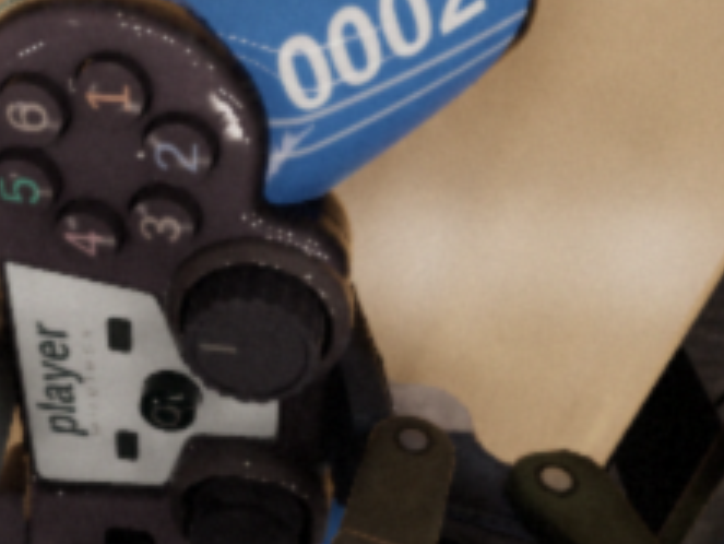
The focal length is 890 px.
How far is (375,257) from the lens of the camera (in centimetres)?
20.2

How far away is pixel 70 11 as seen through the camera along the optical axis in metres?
0.106

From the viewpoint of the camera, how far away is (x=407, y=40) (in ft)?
0.397

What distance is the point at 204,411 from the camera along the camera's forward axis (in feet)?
0.496

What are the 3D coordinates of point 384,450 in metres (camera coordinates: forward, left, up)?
(0.129, -0.002, -0.025)

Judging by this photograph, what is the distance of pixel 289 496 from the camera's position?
156 millimetres

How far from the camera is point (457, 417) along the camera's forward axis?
0.471 ft

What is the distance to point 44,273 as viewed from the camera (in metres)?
0.135

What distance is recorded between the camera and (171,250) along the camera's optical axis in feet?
0.406

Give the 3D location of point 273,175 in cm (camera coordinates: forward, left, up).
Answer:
(12.4, 1.3, 1.4)

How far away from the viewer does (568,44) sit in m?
0.177
